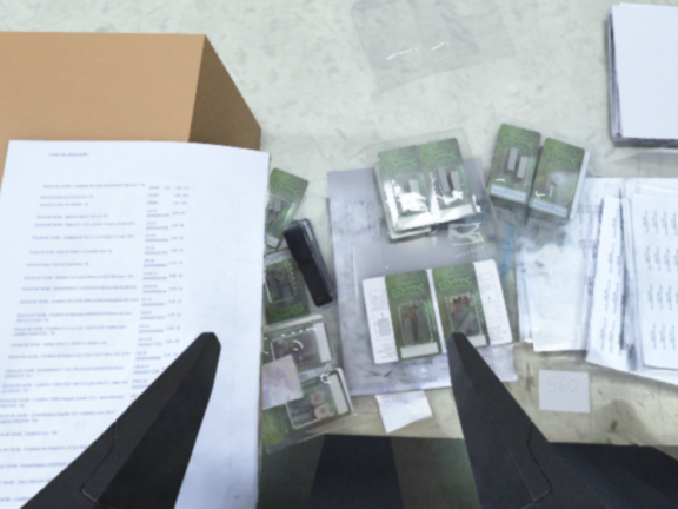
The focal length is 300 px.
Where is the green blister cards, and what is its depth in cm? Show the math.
Position in the image: (444, 186)
Edges: (421, 134), (442, 266)
Span in the image = √((442 - 421)² + (266 - 134)²) = 134 px
Real span ≈ 17.3 cm
Depth = focal length · real span / span in the image = 300 · 17.3 / 134 = 38.7 cm
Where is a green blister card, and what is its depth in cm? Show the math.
Position in the image: (407, 334)
Edges: (405, 272), (420, 358)
Span in the image = √((420 - 405)² + (358 - 272)²) = 87 px
Real span ≈ 10.6 cm
Depth = focal length · real span / span in the image = 300 · 10.6 / 87 = 36.6 cm
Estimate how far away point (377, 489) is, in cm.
47.6
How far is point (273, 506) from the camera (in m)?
1.27
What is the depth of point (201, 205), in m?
0.25
